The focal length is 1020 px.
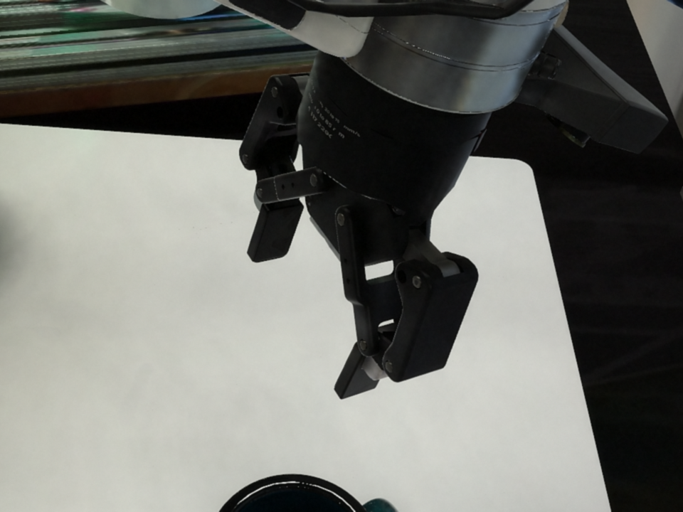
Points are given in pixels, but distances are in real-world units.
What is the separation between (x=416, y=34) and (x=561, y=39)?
104mm

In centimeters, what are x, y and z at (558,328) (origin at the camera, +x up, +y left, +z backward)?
(-6.2, -18.5, -86.2)

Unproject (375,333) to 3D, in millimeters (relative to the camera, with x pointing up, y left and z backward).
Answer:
(-34, -15, -450)

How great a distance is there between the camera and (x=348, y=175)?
408 mm

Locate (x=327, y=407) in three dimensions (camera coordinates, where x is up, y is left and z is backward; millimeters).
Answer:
(-116, 11, -782)

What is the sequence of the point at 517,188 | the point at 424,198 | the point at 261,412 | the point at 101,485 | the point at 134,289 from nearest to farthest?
the point at 424,198
the point at 101,485
the point at 261,412
the point at 134,289
the point at 517,188

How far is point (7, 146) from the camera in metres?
0.962

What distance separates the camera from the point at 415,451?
760 mm

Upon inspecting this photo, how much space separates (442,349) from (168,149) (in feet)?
1.960

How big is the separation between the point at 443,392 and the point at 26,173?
0.431 meters

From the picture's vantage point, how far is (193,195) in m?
0.938

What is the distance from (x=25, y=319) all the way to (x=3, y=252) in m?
0.079

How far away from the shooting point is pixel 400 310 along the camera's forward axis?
45.6 cm

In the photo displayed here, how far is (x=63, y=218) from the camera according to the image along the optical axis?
0.901 meters

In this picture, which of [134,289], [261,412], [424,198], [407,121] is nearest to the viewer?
[407,121]

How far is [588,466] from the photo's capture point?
30.10 inches

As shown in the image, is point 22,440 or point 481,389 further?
point 481,389

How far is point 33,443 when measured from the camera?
73.6cm

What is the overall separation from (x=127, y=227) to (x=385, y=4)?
601mm

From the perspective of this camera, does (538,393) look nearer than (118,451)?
No

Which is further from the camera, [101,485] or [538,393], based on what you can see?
[538,393]

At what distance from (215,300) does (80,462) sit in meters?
0.181

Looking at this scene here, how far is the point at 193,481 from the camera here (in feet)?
2.380
